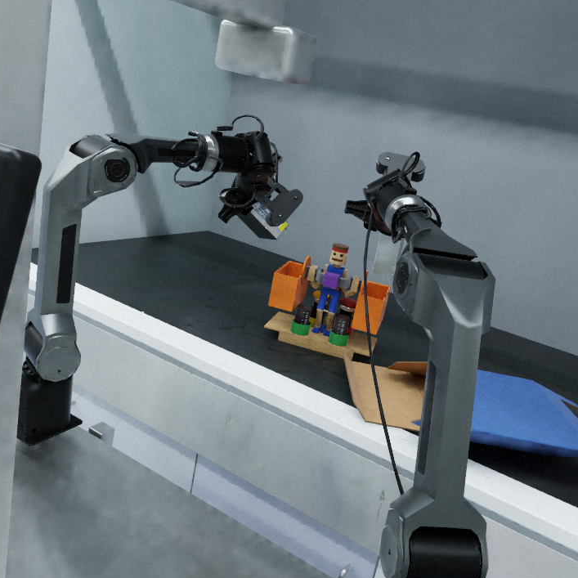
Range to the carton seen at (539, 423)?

About 92 cm.

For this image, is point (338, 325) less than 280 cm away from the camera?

Yep.

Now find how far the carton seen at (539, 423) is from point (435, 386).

About 36 cm.

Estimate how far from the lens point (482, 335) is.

About 153 cm.

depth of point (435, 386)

About 64 cm.

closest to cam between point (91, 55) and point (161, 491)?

Point (161, 491).

